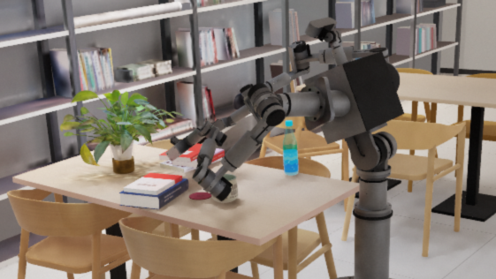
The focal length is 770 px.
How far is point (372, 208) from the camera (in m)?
2.824
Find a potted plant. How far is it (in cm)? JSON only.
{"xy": [133, 102], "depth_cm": 333.7}
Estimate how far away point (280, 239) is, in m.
2.885
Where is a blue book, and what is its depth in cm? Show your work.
Location: (145, 200)
Endpoints: (120, 204), (185, 191)
Size in the image = sqrt((185 - 120)**2 + (204 - 191)**2) = 66 px
Actual size ~ 27.5 cm
Distance from the camera = focal length * actual size / size in the image = 770 * 27.5 / 66 = 320.8 cm
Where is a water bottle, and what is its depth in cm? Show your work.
Location: (287, 152)
Endpoints: (290, 126), (290, 175)
Size in the image = 175 - 126 = 49 px
Actual size ~ 20.5 cm
Distance from the camera = focal length * actual size / size in the image = 770 * 20.5 / 49 = 322.1 cm
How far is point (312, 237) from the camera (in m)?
3.377
